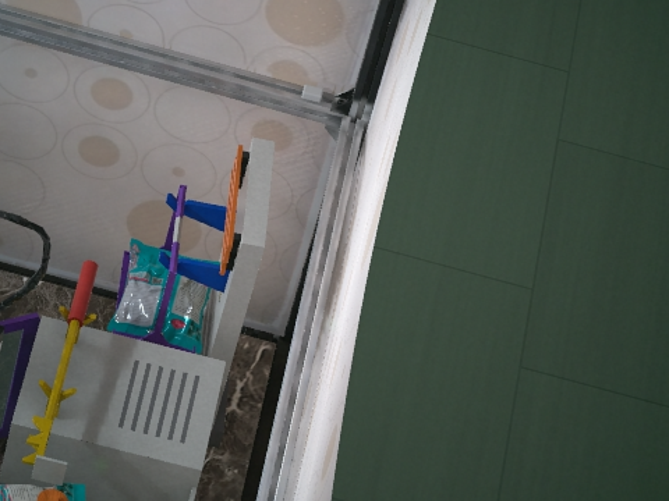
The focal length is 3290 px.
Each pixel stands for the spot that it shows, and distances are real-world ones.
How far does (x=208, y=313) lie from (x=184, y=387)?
315 mm

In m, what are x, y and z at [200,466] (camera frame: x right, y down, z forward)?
(-0.168, 0.271, 4.109)

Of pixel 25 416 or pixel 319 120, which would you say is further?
pixel 319 120

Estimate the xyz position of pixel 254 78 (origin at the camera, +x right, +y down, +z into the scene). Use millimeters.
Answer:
(-106, -228, 4360)

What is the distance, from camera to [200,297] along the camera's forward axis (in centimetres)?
439.5

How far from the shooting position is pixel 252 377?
4.57m

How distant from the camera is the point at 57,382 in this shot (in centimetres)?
408.8

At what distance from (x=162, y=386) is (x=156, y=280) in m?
0.24

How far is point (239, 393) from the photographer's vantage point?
14.913 feet

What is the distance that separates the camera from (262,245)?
4.19 meters

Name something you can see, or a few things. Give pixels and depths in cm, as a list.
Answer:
- stick [48, 466]: 399.6 cm

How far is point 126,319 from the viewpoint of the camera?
14.307 ft

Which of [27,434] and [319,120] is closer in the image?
[27,434]

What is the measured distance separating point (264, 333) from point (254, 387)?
125 millimetres

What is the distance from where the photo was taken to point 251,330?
465.8cm

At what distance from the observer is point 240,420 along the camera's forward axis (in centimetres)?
451.1

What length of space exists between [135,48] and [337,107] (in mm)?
280
